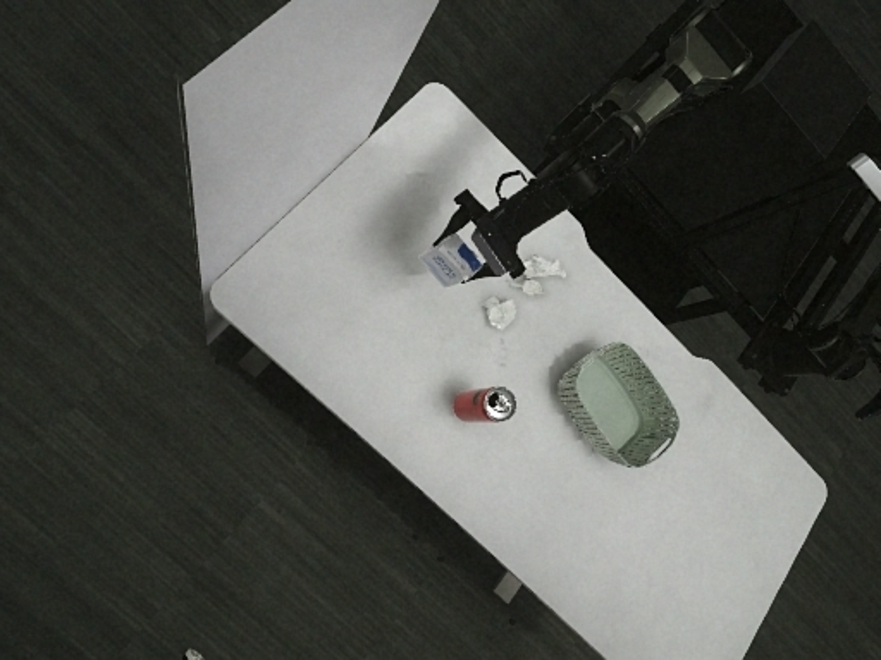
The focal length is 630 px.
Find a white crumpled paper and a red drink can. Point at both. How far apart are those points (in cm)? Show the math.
White crumpled paper: pixel (505, 315), depth: about 115.7 cm
Red drink can: pixel (472, 401), depth: about 102.7 cm
Difference in the image plane: about 15.7 cm
Depth difference = 115.7 - 102.7 = 13.0 cm
Straight-line distance = sqrt(difference in the image plane^2 + depth difference^2) = sqrt(15.7^2 + 13.0^2) = 20.4 cm
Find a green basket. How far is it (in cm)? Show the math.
Position in the image: (594, 401)
Edge pixels: (581, 434), (659, 383)
Apparent size = sqrt((659 - 581)^2 + (434 - 383)^2) = 93 px
Physical size: about 17.0 cm
Distance = focal length * physical size / apparent size = 630 * 17.0 / 93 = 115.2 cm
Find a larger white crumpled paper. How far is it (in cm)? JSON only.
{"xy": [535, 263], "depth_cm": 119.9}
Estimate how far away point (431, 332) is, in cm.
112.3
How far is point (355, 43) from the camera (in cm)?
63.1
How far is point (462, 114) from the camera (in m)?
1.207
